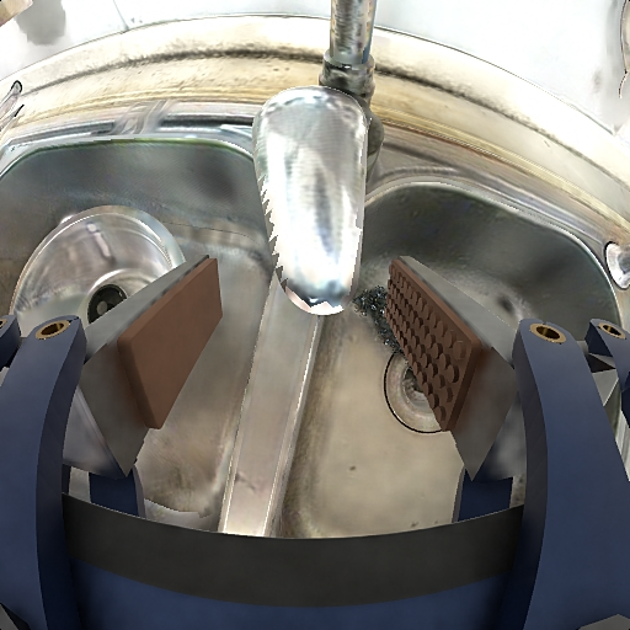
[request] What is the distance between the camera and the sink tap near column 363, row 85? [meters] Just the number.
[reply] 0.121
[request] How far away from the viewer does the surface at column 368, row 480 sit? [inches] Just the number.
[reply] 11.3
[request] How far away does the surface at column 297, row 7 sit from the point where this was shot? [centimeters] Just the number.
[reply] 17.3
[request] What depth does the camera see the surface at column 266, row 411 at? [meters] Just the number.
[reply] 0.159
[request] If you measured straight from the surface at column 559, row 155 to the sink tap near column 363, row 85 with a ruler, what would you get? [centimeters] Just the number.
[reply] 24.1
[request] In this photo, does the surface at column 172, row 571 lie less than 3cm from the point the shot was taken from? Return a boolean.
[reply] True
